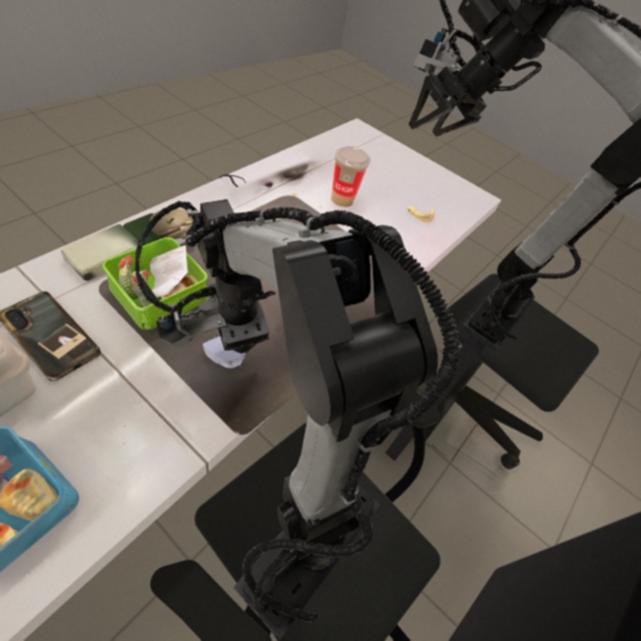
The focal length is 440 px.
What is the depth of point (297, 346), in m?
0.302
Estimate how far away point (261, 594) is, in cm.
49.1
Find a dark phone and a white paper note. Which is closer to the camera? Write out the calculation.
Dark phone: pixel (52, 339), depth ≈ 71.4 cm
White paper note: pixel (165, 275), depth ≈ 82.6 cm
Depths: 71.4 < 82.6
Closer: dark phone
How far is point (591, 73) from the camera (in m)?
0.618
